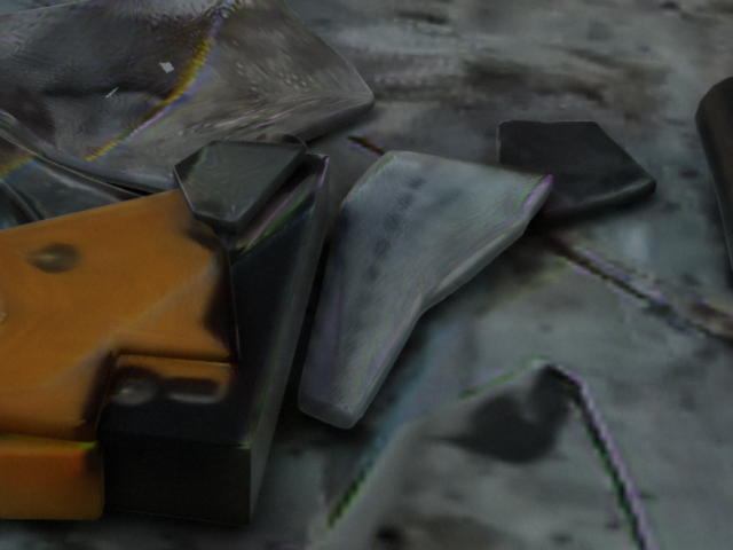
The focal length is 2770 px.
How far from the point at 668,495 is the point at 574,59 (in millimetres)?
180

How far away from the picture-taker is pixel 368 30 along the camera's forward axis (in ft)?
2.483

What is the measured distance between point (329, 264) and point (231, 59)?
0.309 ft

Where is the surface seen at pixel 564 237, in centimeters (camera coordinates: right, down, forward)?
(4.9, -0.9, 68.1)

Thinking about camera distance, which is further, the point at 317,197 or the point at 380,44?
the point at 380,44

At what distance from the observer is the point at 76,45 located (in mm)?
721

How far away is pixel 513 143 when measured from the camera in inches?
27.69

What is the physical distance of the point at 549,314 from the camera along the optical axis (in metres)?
0.656

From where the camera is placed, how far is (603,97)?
734 millimetres

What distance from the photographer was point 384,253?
65.4 cm

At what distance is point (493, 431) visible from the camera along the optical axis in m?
0.620

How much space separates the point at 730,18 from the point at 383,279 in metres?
0.173

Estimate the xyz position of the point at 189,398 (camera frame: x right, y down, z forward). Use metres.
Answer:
(-0.037, 0.026, 0.587)

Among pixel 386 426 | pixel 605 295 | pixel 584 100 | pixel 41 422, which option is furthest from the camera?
pixel 584 100

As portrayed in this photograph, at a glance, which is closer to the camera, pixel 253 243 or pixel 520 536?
pixel 520 536

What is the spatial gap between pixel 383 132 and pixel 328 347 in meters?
0.105

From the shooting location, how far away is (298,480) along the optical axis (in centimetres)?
60.3

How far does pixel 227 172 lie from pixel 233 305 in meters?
0.048

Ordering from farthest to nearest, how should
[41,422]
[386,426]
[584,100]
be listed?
[584,100], [386,426], [41,422]

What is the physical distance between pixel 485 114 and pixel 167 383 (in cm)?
16.7

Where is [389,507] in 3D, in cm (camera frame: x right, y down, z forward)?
(0.5, 5.0, 59.8)

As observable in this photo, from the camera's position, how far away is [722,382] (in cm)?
63.8

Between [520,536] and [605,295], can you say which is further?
[605,295]
